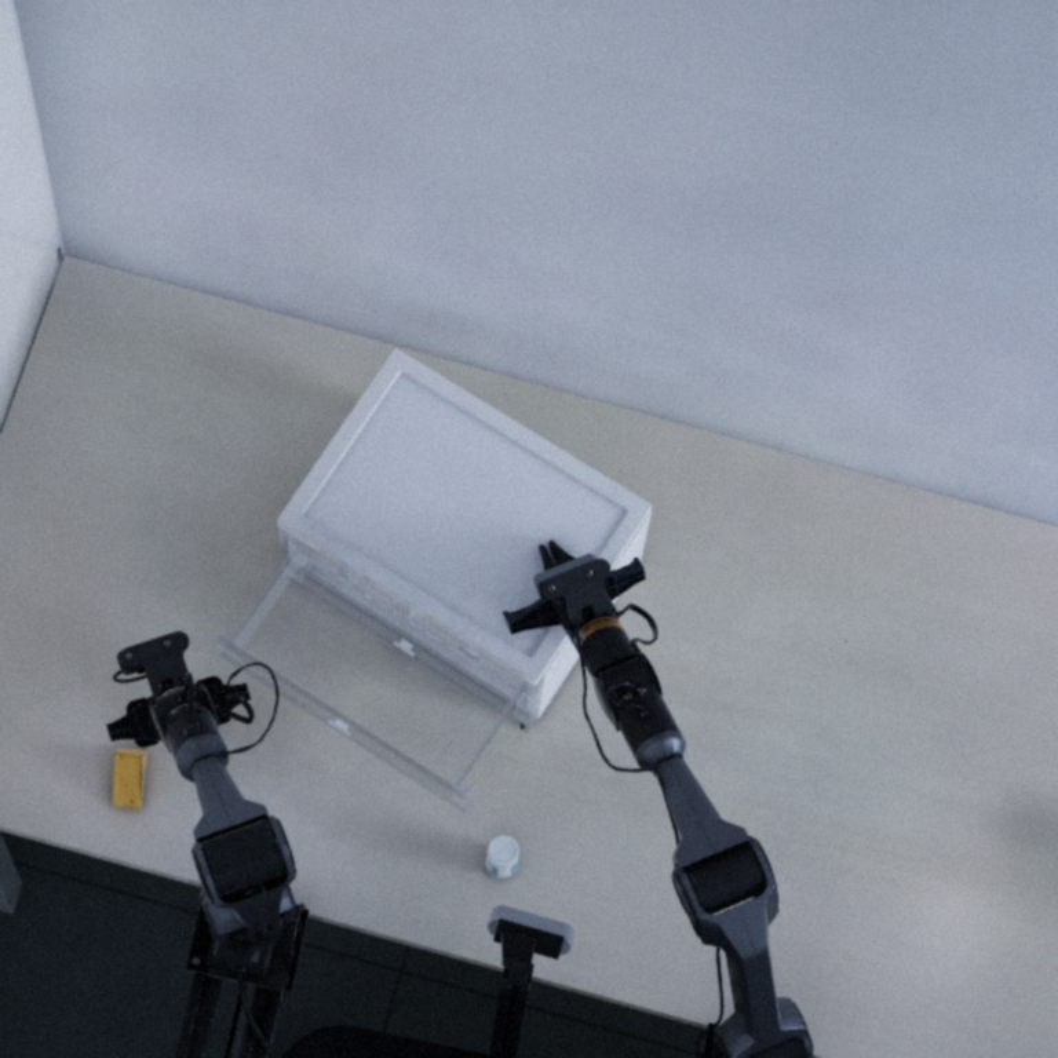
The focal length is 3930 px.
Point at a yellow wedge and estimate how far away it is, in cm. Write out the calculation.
Location: (127, 788)
Opposite edges: (125, 807), (130, 749)
Size in the image = √((130 - 125)² + (807 - 749)²) = 58 px
Real size ≈ 6.8 cm
Depth = focal length × real size / size in the image = 3930 × 6.8 / 58 = 460.8 cm
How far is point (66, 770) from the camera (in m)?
4.576
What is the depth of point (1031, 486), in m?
4.602
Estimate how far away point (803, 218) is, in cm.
402.8
